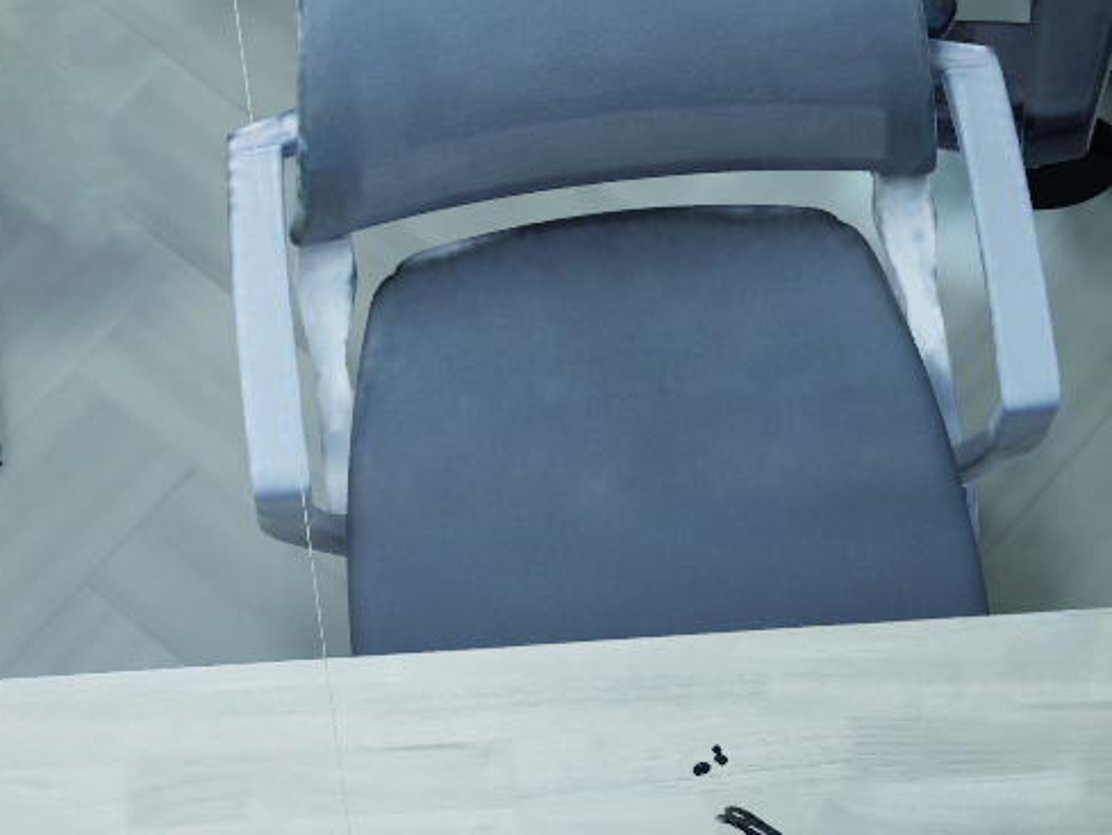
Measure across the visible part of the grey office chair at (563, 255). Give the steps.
Physical size ≈ 59.0 cm
Edges: (232, 277), (1034, 224)
Apparent size = √((1034 - 232)² + (277 - 224)²) = 804 px
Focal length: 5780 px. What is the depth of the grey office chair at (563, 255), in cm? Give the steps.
Depth = focal length · physical size / apparent size = 5780 · 59.0 / 804 = 424.2 cm
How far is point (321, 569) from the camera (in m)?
4.874
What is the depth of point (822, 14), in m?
4.253
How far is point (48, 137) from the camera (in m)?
5.086
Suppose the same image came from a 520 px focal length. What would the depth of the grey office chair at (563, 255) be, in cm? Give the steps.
Depth = focal length · physical size / apparent size = 520 · 59.0 / 804 = 38.2 cm
